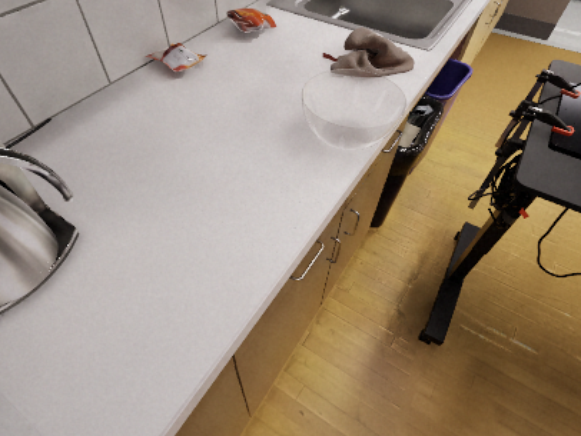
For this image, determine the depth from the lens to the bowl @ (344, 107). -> 30.7 inches.
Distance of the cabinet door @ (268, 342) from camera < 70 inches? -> Yes.
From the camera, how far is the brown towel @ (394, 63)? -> 35.6 inches.
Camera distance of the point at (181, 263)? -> 21.1 inches.
